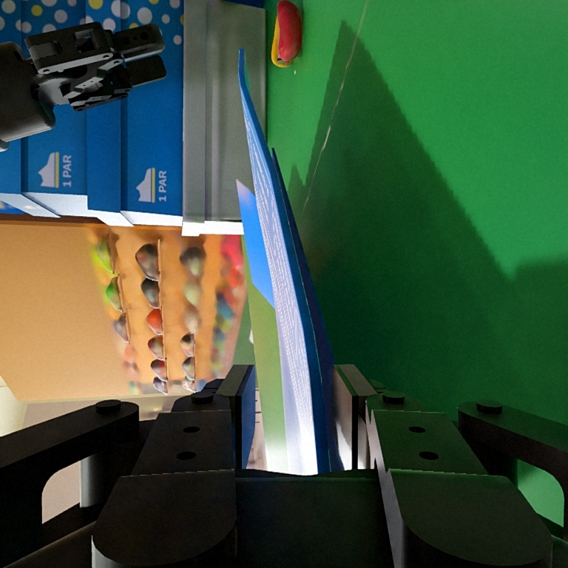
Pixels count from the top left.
[request] Am I right that the flat blue box seen at 314,433 is closer to the camera than the spot at pixel 234,167, or not? (Y/N)
[reply] Y
[request] Camera distance of the spot at pixel 265,75, in meters?
[reply] Its depth is about 0.588 m.
[request] Checking: how far is the spot at pixel 487,404 from my camera right now, in meters?
[reply] The spot at pixel 487,404 sits about 0.087 m away.
[request] 0.7 m: is the spot at pixel 273,265 farther than that from the camera? (Y/N)
[reply] N
